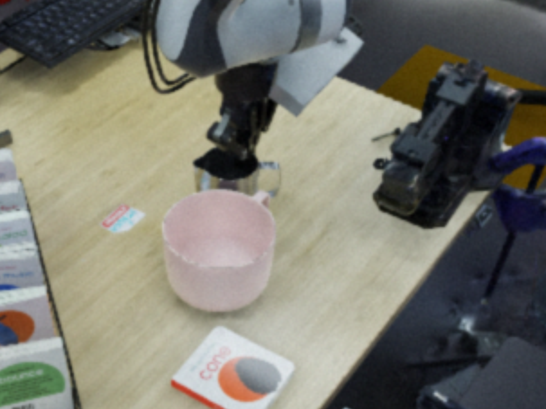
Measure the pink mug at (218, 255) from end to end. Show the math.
Actual span: about 14.4 cm
Opposite edges: (218, 189), (218, 311)
Span in pixels = 311 - 189 = 122 px
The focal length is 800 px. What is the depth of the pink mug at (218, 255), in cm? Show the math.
Depth = focal length * actual span / span in pixels = 800 * 14.4 / 122 = 94.4 cm
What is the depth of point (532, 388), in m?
0.902
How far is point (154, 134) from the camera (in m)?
1.131
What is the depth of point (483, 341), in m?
1.861
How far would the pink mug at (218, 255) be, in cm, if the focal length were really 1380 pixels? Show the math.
Depth = focal length * actual span / span in pixels = 1380 * 14.4 / 122 = 162.9 cm
